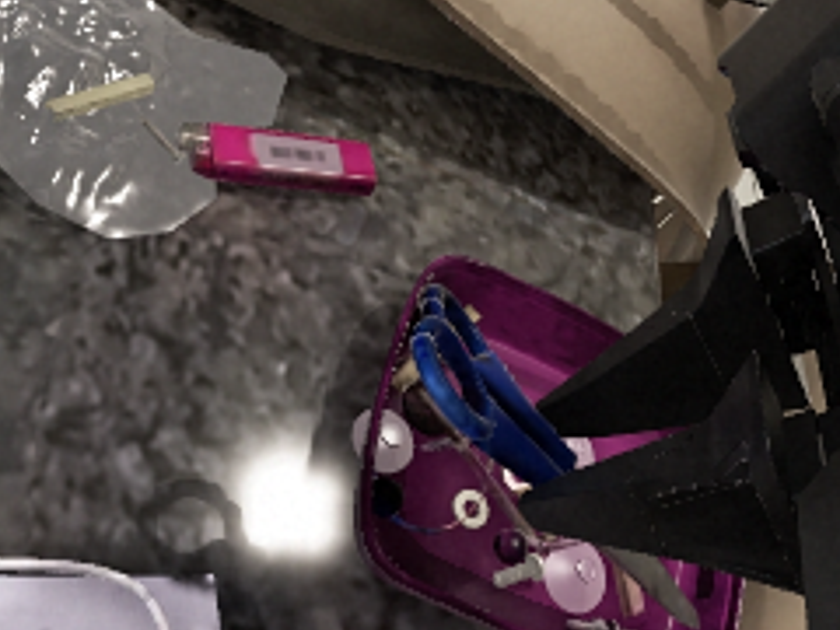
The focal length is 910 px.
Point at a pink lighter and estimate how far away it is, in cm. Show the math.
Location: (267, 155)
Endpoints: (178, 148), (373, 167)
Span in the image = √((373 - 178)² + (167 - 148)²) = 196 px
Physical span ≈ 7.9 cm
Distance from the camera = focal length · physical span / span in the image = 910 · 7.9 / 196 = 36.7 cm
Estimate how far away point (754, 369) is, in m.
0.159
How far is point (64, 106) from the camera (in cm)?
31.8
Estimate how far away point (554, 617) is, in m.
0.305
